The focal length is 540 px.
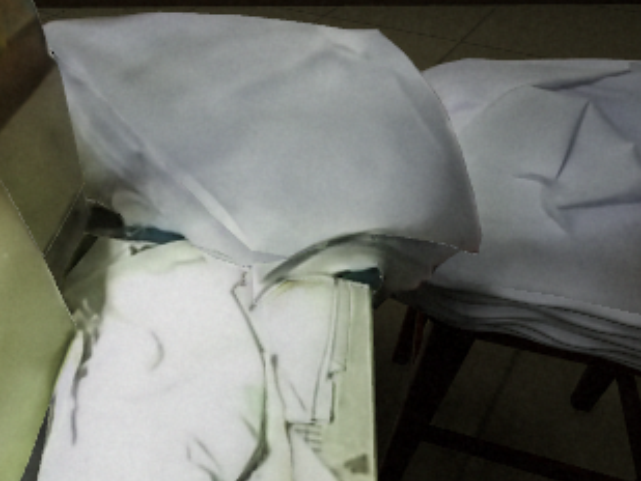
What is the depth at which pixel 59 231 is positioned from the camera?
9.10 inches

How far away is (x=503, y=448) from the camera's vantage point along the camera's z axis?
81.6 centimetres

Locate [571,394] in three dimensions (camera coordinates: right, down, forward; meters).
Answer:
(0.426, 0.273, 1.115)

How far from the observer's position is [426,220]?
296 millimetres

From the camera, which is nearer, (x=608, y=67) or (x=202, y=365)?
(x=202, y=365)

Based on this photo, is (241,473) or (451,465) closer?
(241,473)

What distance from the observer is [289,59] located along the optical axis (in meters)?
0.331

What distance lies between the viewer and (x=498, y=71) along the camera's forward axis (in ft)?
2.401

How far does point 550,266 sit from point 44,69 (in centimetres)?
45.3

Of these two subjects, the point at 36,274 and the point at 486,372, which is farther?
the point at 486,372

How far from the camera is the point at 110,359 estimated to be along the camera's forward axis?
205 mm

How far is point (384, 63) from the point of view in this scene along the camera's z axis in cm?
37.0

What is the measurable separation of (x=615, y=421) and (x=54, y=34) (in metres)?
1.100

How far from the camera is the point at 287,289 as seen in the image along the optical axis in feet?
0.826

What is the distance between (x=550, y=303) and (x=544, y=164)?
0.543 ft

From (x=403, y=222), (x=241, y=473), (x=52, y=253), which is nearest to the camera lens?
(x=241, y=473)

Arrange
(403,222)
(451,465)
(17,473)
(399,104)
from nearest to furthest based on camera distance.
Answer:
(17,473) < (403,222) < (399,104) < (451,465)

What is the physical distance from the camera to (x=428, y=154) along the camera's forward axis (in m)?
0.315

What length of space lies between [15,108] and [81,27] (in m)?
0.236

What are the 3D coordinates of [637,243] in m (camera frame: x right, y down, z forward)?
(0.262, 0.001, 0.547)

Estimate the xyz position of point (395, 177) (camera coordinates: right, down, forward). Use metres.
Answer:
(0.035, -0.033, 0.290)

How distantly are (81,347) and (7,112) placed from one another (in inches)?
3.89

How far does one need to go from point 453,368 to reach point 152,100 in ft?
1.720
